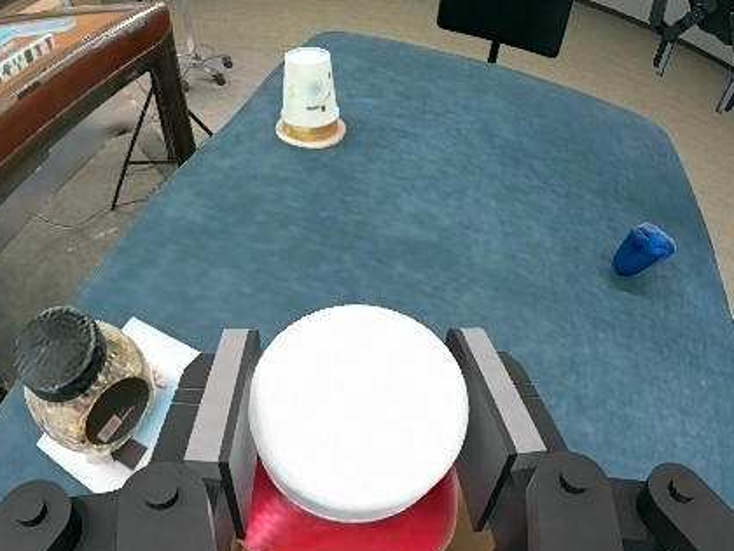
the small blue container near column 647, row 252 depth beyond the glass jar near column 119, row 390 (cm) ... 13.1
the spot at column 112, row 263 depth beyond the spot at column 172, row 473 (cm) ... 35.1
the spot at column 11, row 294 depth beyond the spot at column 165, row 237 (cm) ... 77.3
the spot at column 547, row 48 depth from viewpoint (cm) ... 132.9
the spot at column 439, row 20 depth from viewpoint (cm) ... 137.3
distance from camera to the spot at column 247, row 312 (cm) ... 38.4
3D dist the spot at column 247, row 312 to the glass jar near column 119, row 390 (cm) ... 14.4
